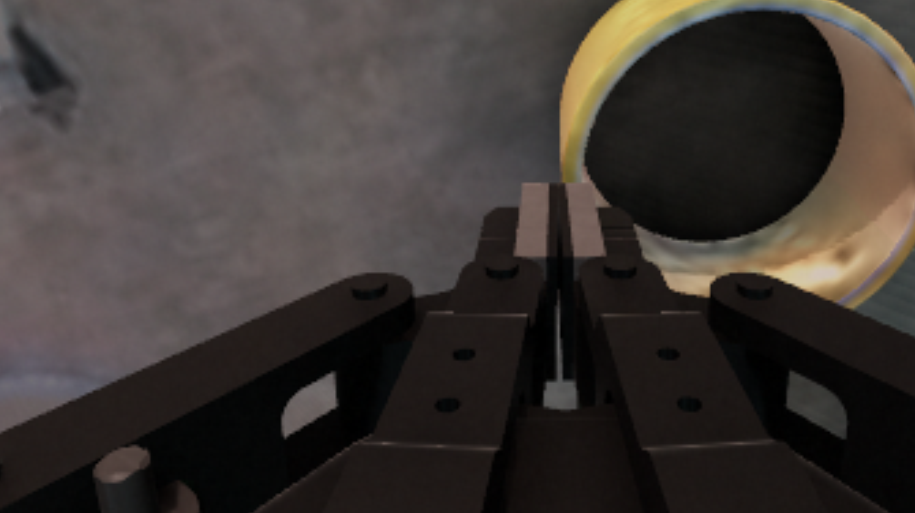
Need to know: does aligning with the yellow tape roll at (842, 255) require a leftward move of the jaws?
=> No
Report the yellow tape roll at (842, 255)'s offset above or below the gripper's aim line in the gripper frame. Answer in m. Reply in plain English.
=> The up/down move of the end effector in its own frame that lines it up with the yellow tape roll at (842, 255) is 0.02 metres down.
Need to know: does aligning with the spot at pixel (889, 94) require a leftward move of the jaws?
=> No
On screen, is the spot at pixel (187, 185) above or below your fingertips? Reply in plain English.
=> The spot at pixel (187, 185) appears above the fingertips in the frame.
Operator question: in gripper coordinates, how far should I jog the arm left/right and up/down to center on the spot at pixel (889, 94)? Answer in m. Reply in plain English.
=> The alignment correction needed for the spot at pixel (889, 94) in the gripper's own frame is 0.08 metres right and 0.02 metres up.
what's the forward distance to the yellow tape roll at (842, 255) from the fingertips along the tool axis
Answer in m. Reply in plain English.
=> The yellow tape roll at (842, 255) lies ahead of the gripper tips, along the gripper axis, by 0.04 metres.
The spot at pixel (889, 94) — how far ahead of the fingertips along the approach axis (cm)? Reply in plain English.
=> Depth-wise, along the approach, the spot at pixel (889, 94) lies in front of the fingers by 4 centimetres.
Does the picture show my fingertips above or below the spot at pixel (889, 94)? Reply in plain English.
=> The fingertips appear below the spot at pixel (889, 94) in the picture.
